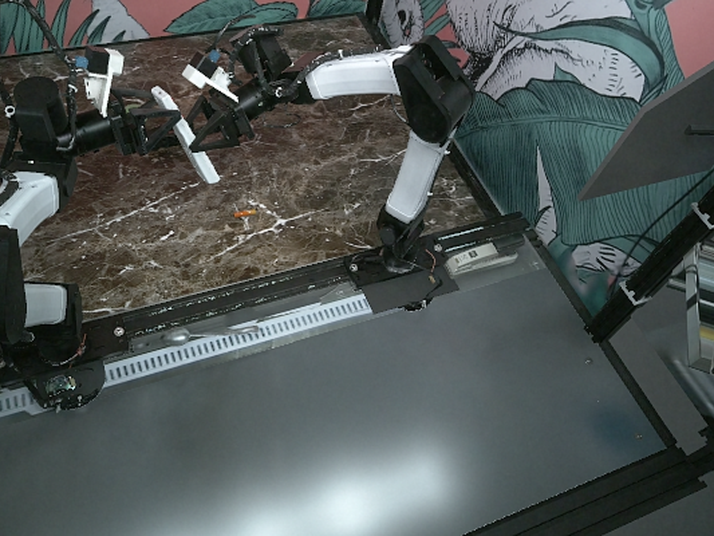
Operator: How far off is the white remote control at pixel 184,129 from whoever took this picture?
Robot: 102.0 cm
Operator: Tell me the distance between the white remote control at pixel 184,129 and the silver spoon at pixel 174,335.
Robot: 33.7 cm
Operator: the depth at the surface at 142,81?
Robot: 142.0 cm
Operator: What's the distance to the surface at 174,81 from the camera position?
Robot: 143.7 cm
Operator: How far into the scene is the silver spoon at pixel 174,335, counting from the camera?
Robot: 107.0 cm
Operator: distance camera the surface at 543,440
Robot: 108.7 cm
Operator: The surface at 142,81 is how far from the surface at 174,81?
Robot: 6.9 cm
